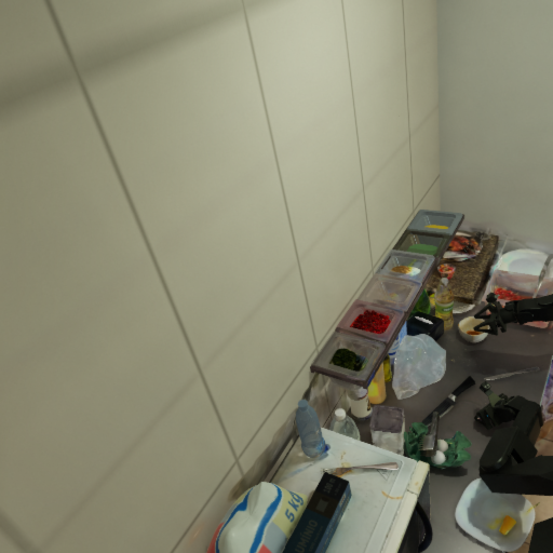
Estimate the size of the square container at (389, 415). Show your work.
Physical size ~ 10.4 cm
Edge pixels: (371, 416), (402, 420)
Size in pixels = sqrt((402 - 371)**2 + (420 - 416)**2) = 31 px
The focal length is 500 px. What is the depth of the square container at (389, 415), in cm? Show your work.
Distance from the camera = focal length * physical size / size in pixels = 500 * 10.4 / 31 = 167.7 cm
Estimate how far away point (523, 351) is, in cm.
196.8
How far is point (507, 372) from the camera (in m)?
1.903
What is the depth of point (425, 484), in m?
1.325
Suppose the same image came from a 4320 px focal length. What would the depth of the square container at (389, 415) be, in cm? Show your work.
Distance from the camera = focal length * physical size / size in pixels = 4320 * 10.4 / 31 = 1449.3 cm
